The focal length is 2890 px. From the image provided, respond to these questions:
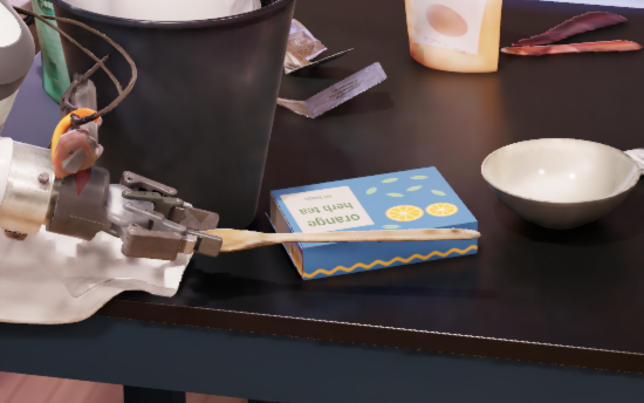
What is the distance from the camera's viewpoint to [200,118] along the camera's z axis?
117.19 inches

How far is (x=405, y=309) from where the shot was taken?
9.585 ft

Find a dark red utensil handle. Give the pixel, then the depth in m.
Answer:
(569, 27), 3.618 m

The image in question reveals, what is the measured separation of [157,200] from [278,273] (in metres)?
0.16

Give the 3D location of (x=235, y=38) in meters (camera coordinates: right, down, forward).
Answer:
(-0.088, -0.166, 2.940)

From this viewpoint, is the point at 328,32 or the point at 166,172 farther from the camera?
the point at 328,32

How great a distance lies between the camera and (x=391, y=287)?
2968 mm

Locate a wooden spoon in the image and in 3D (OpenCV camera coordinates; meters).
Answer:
(244, 241), at (-0.079, 0.041, 2.927)

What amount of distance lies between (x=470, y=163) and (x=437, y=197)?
0.18m

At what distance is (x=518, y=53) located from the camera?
354.8 centimetres

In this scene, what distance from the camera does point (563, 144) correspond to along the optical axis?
3.17 metres

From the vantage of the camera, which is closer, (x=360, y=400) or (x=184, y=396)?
(x=360, y=400)

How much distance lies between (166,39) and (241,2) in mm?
138

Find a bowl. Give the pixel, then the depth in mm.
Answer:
(534, 185), 3154 mm

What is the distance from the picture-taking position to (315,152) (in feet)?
10.78

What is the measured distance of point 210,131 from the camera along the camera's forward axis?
9.807 feet

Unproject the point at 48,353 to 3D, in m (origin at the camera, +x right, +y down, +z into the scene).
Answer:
(-0.286, 0.158, 3.019)

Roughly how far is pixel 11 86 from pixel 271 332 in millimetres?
361

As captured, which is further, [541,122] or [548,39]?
[548,39]

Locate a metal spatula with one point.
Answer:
(294, 66)

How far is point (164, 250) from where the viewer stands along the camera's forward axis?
9.423 ft
